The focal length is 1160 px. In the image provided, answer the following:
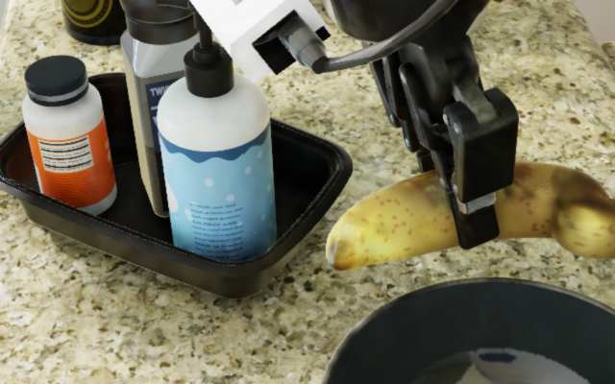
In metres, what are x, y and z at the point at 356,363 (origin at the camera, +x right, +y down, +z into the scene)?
(0.026, 0.089, 0.603)

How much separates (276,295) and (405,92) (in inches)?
8.54

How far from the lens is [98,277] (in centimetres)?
73.8

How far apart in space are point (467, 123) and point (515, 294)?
0.162 meters

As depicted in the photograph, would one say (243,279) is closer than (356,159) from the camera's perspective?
Yes

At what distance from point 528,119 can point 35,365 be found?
1.310ft

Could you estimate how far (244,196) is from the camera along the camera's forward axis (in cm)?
68.5

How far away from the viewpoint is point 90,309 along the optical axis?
0.716 meters

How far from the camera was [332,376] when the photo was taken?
0.577 m

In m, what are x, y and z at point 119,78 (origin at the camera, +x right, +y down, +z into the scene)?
(-0.135, -0.082, 0.832)

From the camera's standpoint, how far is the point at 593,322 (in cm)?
61.4

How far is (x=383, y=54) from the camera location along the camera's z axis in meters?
0.410

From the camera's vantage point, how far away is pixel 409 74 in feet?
1.747

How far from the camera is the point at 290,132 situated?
2.555 ft

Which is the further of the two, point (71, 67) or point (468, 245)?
point (71, 67)

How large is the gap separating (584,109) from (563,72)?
0.052 meters

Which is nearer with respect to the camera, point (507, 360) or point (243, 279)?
point (507, 360)

